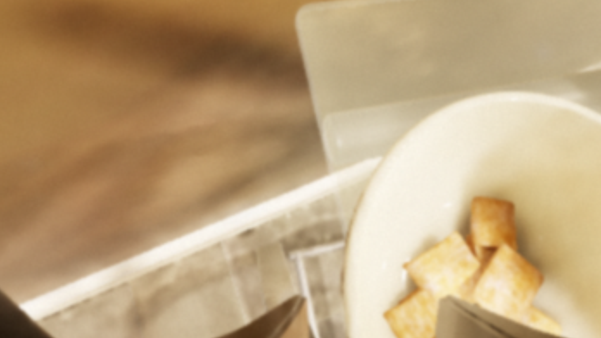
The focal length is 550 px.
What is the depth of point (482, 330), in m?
0.081
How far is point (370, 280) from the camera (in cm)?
18.9
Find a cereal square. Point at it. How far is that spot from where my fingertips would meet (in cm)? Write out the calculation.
Where the fingertips would meet: pixel (372, 312), depth ≈ 11.5 cm
Cereal square: pixel (515, 276), depth ≈ 19.7 cm
Forward = object depth − fingertip depth = 19.7 − 11.5 = 8.2 cm
Right of the fingertips ≈ 5.5 cm
Down from the fingertips ≈ 1.8 cm
Total distance = √(forward² + right² + down²) = √(8.2² + 5.5² + 1.8²) = 10.0 cm
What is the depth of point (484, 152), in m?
0.200
